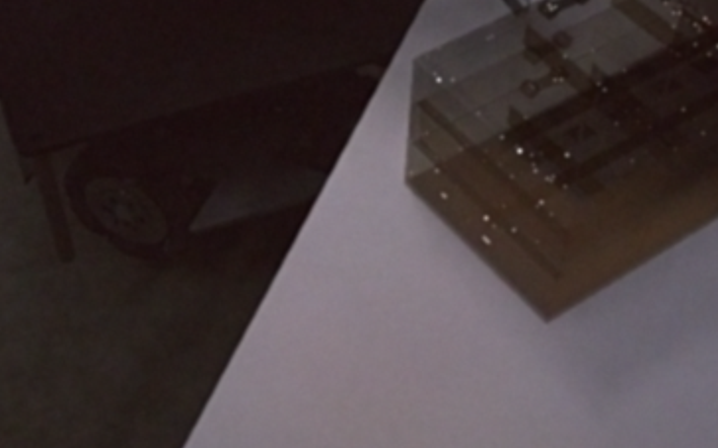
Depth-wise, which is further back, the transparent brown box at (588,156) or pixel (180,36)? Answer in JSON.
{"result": "pixel (180,36)"}
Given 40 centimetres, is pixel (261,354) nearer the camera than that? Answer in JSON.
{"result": false}
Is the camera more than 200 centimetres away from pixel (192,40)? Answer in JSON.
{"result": false}
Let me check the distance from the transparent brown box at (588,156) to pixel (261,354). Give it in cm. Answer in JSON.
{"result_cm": 20.5}
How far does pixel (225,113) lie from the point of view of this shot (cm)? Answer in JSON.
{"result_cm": 136.6}
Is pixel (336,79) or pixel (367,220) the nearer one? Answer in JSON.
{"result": "pixel (367,220)"}
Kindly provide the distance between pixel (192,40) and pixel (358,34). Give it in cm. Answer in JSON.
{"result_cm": 17.6}
